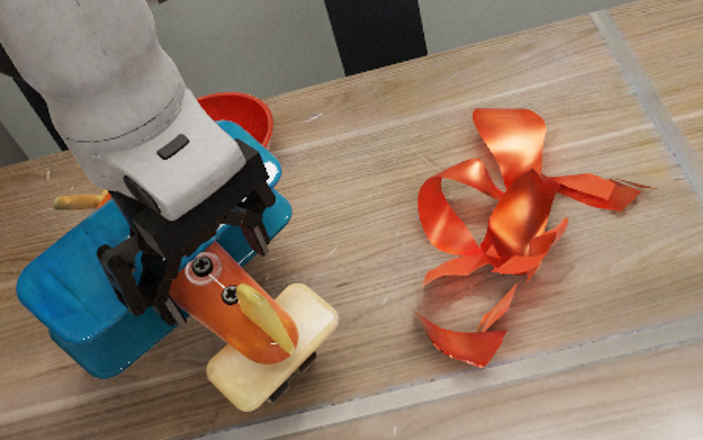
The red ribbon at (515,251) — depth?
0.730 metres
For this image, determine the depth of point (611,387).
0.631 metres
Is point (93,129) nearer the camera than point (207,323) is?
yes
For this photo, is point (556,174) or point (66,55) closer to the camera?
point (66,55)
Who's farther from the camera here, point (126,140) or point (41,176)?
point (41,176)
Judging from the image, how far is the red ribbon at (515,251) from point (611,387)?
0.156 metres
